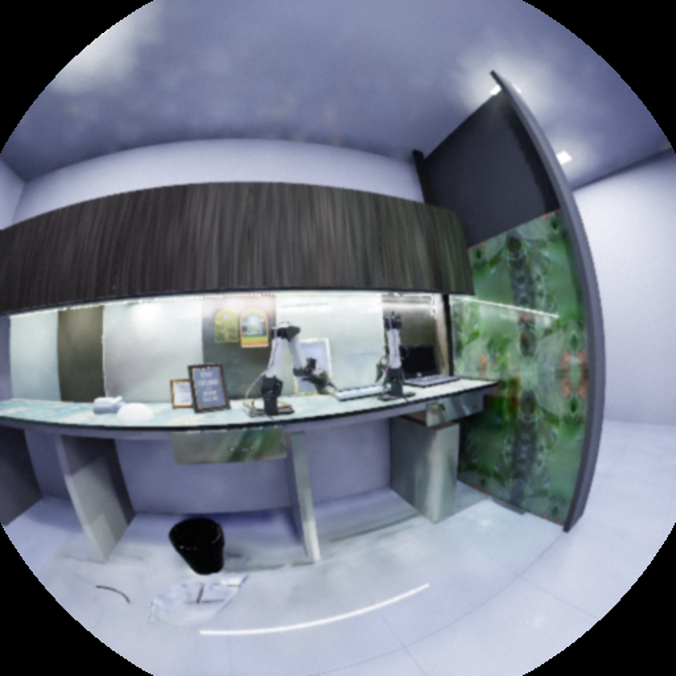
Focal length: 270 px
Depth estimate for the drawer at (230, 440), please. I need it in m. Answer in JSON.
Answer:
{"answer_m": 0.93}
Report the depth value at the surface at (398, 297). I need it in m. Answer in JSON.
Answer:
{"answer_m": 1.85}
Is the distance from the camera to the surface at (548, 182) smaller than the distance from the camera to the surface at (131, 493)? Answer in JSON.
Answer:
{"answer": true}
